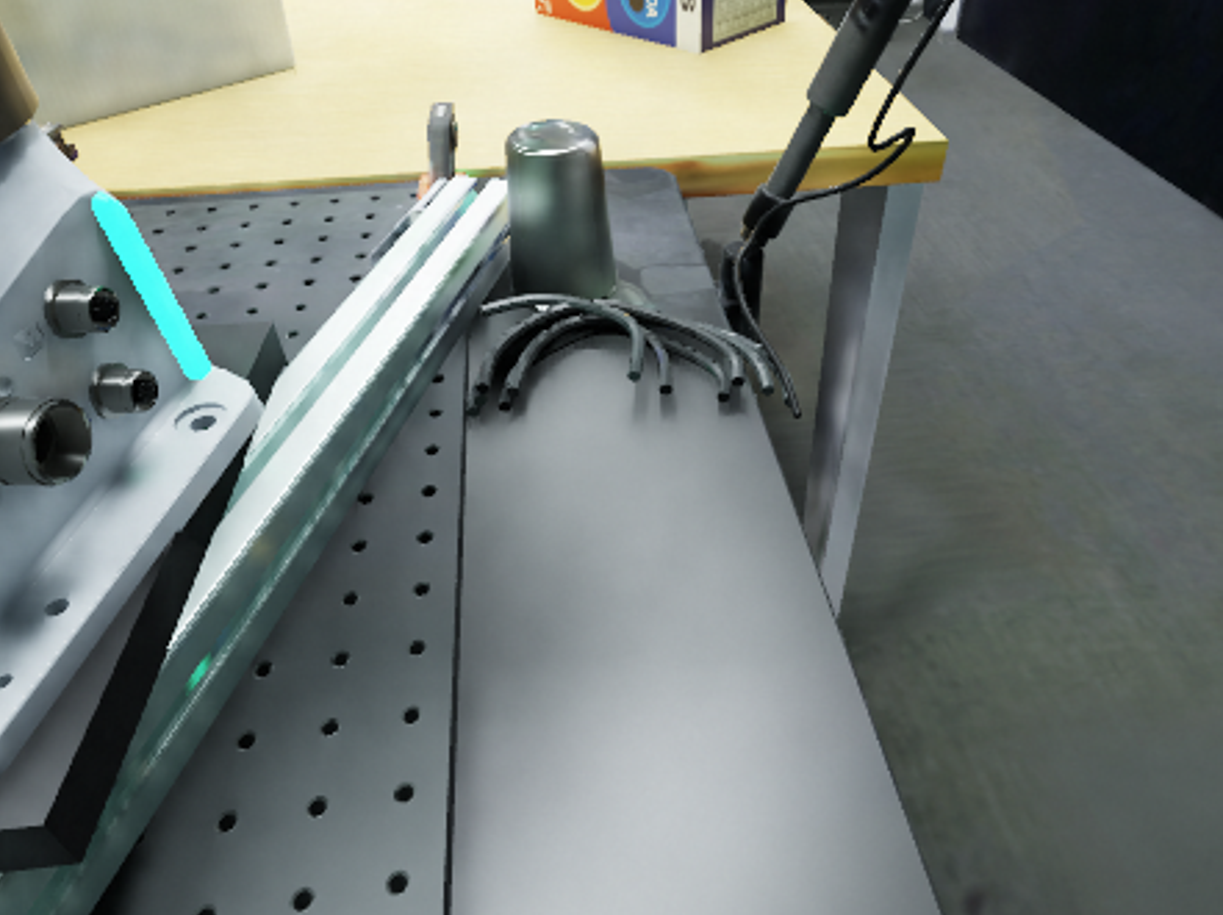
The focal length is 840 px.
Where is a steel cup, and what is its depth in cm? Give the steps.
Pixel: (561, 228)
Edges: (507, 212), (606, 207)
Size in pixels = √((606 - 507)² + (212 - 207)²) = 99 px
Real size ≈ 5.3 cm
Depth = focal length · real size / size in pixels = 840 · 5.3 / 99 = 45.0 cm
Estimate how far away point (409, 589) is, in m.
0.314
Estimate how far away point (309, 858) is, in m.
0.240
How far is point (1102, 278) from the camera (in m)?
1.925
